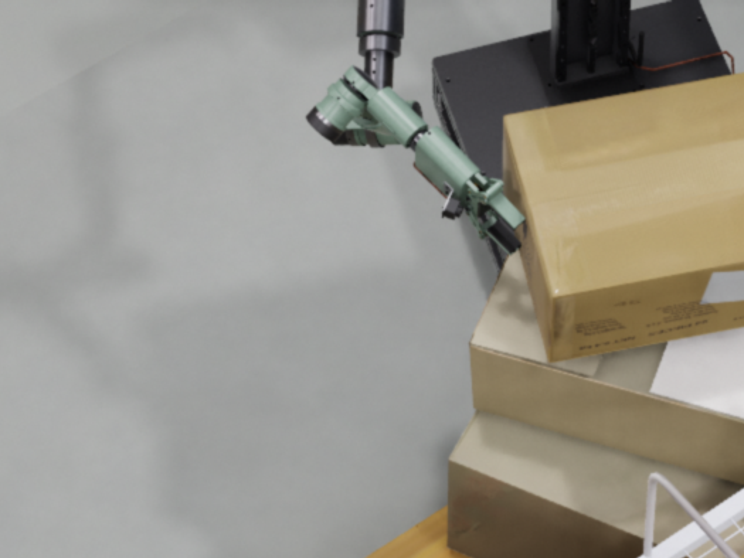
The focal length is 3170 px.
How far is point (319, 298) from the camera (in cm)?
611.8
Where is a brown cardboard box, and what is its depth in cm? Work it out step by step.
Position in the image: (702, 254)
Opposite edges: (665, 86), (711, 332)
Apparent size = sqrt((711 - 665)**2 + (332 - 86)**2) = 250 px
Actual size ~ 36.1 cm
Distance = focal length * actual size / apparent size = 3170 * 36.1 / 250 = 457.7 cm
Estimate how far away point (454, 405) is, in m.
5.985
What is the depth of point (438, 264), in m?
6.162
